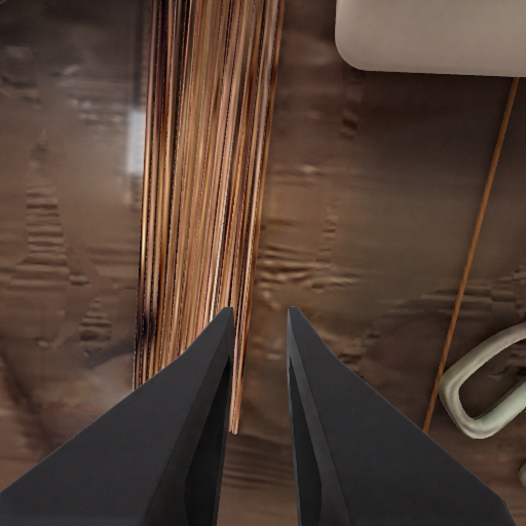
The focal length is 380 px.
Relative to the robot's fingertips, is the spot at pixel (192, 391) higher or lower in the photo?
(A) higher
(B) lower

B

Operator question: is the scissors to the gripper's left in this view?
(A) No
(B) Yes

A

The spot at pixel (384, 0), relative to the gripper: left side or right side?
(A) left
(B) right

B

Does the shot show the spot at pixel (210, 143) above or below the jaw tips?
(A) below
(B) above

B

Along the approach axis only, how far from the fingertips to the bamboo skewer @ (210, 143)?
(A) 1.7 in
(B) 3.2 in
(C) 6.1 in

B

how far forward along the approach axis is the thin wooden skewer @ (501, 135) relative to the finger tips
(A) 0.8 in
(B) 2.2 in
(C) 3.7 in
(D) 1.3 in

C

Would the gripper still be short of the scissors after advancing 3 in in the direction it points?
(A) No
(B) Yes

A

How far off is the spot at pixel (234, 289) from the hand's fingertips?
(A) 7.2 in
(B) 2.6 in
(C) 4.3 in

B

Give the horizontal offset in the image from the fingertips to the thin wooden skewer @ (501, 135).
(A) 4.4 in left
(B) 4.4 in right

B

